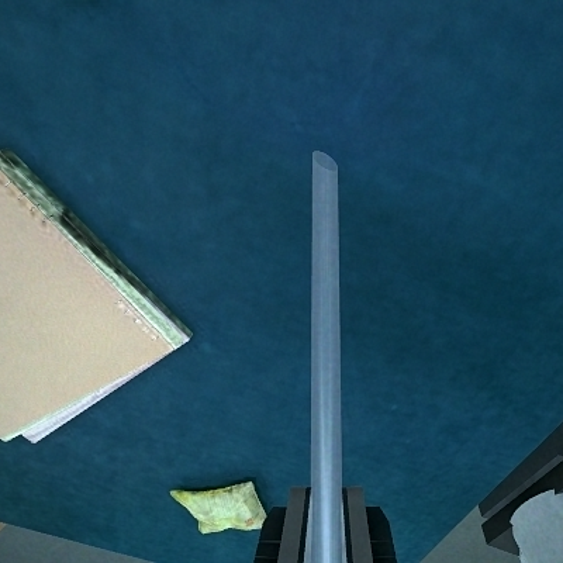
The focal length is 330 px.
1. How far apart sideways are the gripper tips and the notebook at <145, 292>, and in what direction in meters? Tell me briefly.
Around 0.167 m to the left.
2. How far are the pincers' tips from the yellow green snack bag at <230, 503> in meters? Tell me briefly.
About 0.395 m from the yellow green snack bag at <230, 503>.
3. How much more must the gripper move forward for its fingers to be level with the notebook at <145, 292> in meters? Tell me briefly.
I'd say 0.210 m.
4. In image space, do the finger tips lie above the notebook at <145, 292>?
No.
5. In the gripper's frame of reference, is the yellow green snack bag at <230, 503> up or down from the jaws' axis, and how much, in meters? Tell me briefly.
You'd move 0.278 m down.
